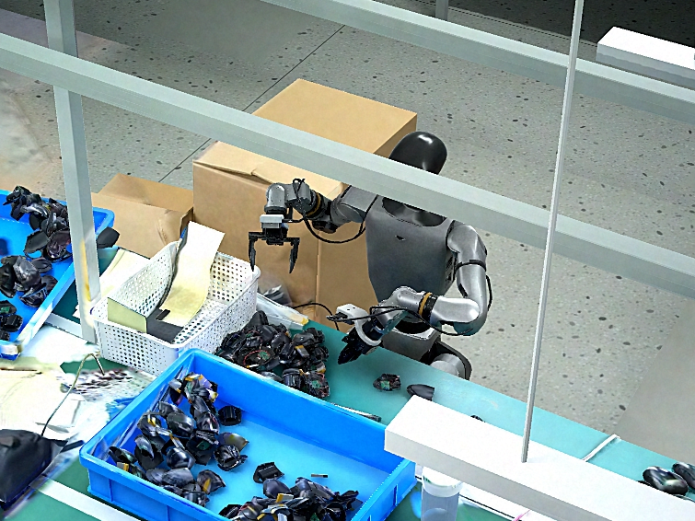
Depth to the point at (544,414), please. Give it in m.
3.34 m.
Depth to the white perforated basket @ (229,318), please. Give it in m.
3.46 m.
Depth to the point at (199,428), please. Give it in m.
3.19 m.
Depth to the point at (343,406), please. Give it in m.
3.35 m.
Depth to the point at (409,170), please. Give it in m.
2.20 m.
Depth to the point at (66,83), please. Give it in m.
2.44 m.
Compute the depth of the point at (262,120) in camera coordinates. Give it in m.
2.31 m.
